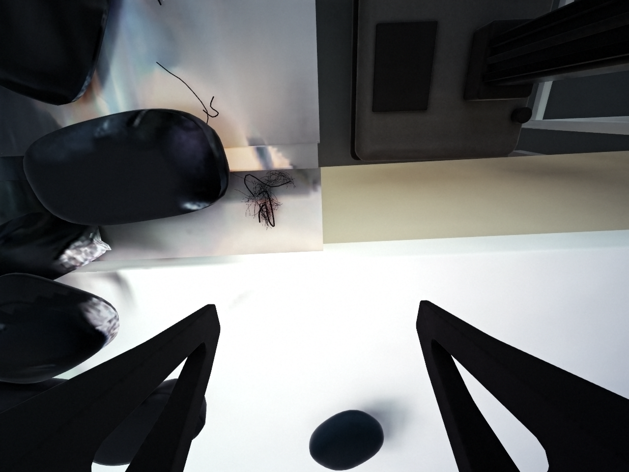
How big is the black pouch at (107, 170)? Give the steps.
Physical size ≈ 15.5 cm
Endpoints: (29, 183), (224, 151)
Apparent size = √((224 − 29)² + (183 − 151)²) = 198 px
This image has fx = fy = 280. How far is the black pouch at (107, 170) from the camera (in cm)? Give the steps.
Distance = focal length × physical size ÷ apparent size = 280 × 15.5 ÷ 198 = 21.9 cm
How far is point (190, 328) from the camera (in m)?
0.089
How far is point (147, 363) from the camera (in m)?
0.069
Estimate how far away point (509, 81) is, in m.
0.585
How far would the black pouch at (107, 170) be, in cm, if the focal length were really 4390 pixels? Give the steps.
Distance = focal length × physical size ÷ apparent size = 4390 × 15.5 ÷ 198 = 343.7 cm
